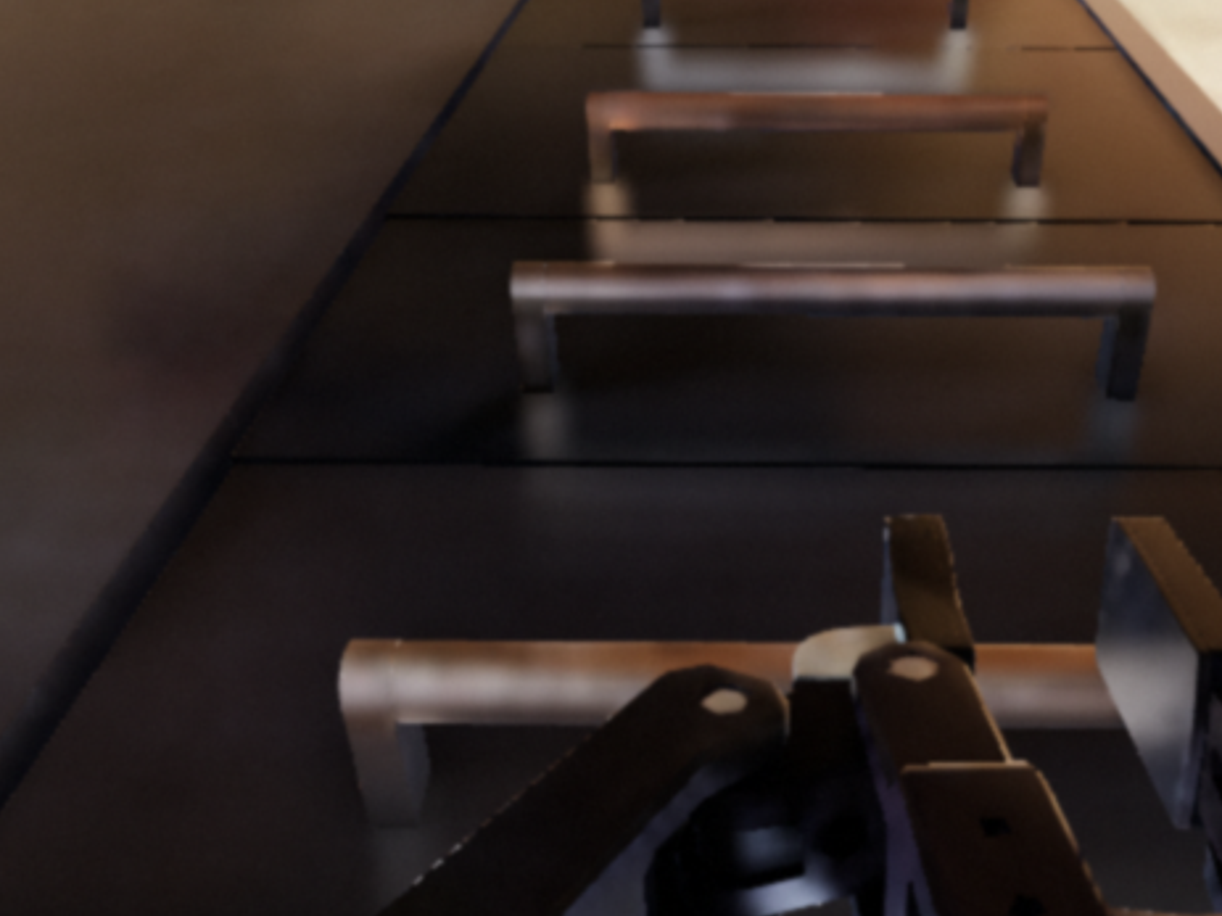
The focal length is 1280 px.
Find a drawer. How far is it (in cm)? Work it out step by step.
Position in the image: (782, 159)
Endpoints: (441, 133), (1187, 136)
Span in pixels = √((1187 - 441)² + (136 - 133)²) = 746 px
True span ≈ 31.2 cm
Distance from the camera = focal length × true span / span in pixels = 1280 × 31.2 / 746 = 53.5 cm
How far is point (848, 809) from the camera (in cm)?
12.2
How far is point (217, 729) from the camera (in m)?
0.249
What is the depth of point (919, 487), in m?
0.320
